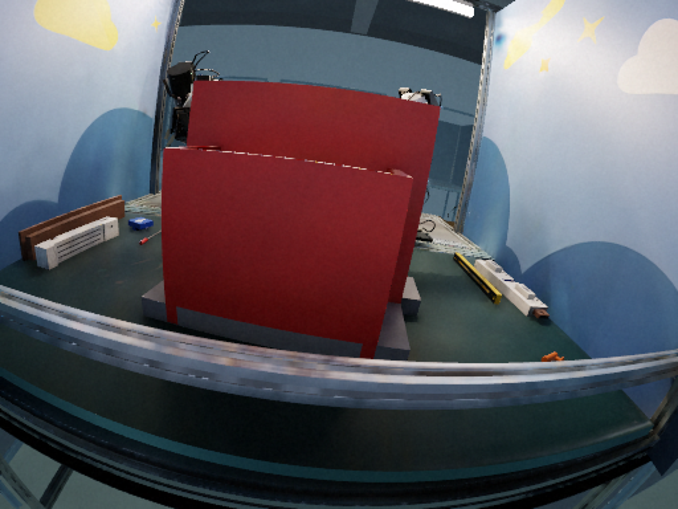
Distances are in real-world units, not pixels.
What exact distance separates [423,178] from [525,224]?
0.55m

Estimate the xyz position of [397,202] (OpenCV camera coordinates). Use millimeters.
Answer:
(60, -53, 326)

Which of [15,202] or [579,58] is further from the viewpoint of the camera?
[579,58]

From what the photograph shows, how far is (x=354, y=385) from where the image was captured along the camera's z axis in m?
0.23

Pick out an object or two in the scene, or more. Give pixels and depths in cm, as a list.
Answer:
- red toy structure (334, 191): 32.7 cm
- long white block (493, 271): 75.5 cm
- track (491, 293): 63.4 cm

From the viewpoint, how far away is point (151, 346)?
0.22 metres

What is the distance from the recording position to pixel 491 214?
39.65 inches

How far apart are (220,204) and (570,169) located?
75.4cm

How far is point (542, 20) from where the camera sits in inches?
25.97

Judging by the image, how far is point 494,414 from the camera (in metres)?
0.32

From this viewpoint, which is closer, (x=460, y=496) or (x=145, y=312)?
(x=460, y=496)

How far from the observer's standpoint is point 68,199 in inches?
25.55

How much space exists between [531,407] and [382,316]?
0.23 meters

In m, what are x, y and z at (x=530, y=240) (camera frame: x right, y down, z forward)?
(0.518, -0.038, 0.778)

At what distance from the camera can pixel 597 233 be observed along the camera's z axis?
52.8cm

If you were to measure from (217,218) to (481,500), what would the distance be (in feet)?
1.34

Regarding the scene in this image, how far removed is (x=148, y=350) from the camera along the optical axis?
0.21 meters

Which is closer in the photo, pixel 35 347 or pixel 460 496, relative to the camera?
pixel 460 496
